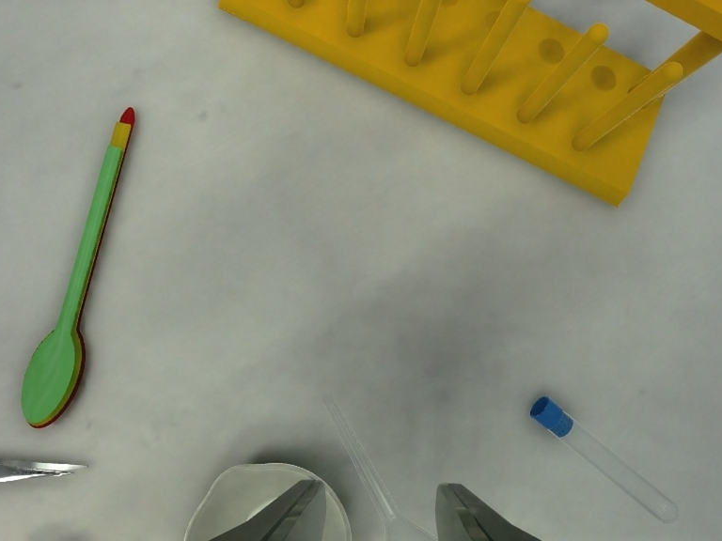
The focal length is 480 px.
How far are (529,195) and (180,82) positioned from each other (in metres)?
0.19

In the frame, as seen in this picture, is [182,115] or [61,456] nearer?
[61,456]

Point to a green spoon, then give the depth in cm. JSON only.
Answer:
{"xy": [40, 378], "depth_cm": 21.3}

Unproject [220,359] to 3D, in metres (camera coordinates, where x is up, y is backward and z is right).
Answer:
(-0.041, -0.226, -0.065)

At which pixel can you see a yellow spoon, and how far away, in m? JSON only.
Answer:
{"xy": [122, 139], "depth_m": 0.233}

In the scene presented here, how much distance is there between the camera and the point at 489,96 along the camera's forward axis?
0.798ft

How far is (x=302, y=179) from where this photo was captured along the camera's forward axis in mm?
242

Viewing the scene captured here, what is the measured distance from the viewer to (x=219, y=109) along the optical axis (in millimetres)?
244

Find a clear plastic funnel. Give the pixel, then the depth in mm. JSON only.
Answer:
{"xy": [378, 491], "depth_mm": 205}

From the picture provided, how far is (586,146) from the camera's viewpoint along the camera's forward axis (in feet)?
0.78

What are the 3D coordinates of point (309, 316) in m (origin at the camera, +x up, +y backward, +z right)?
(-0.022, -0.232, -0.024)

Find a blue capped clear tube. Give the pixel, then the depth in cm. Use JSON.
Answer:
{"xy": [625, 481], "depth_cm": 22.1}

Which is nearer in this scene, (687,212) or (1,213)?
(1,213)

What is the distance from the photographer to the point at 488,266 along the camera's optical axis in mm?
244

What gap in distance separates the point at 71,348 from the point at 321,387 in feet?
0.36

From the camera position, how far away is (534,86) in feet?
0.81

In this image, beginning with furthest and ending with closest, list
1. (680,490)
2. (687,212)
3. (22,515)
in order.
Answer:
(687,212) > (680,490) > (22,515)

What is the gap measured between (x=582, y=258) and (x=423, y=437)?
12.4cm

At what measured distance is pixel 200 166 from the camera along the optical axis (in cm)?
23.9

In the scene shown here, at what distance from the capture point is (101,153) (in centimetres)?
23.5

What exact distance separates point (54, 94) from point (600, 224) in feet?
0.93
